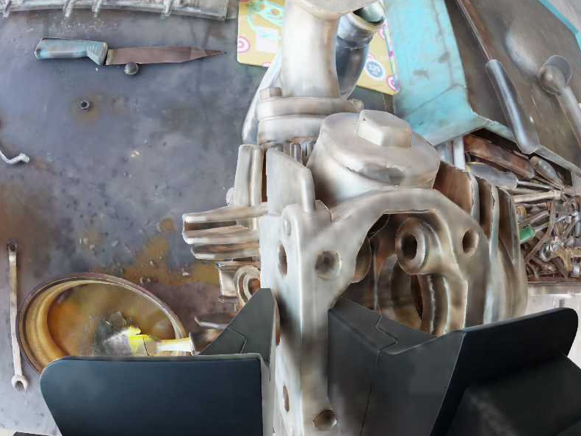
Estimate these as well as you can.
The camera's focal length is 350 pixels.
the brown round tin at (x=62, y=315) ahead of fingertips along the tool axis = 19.3cm.
wrist cam up-down from the gripper axis to the brown round tin at (x=62, y=315) = Down 11.9cm.
delta to the knife at (x=73, y=48) (gripper frame) = Left 20.7cm, up 16.9cm, forward 29.8cm.
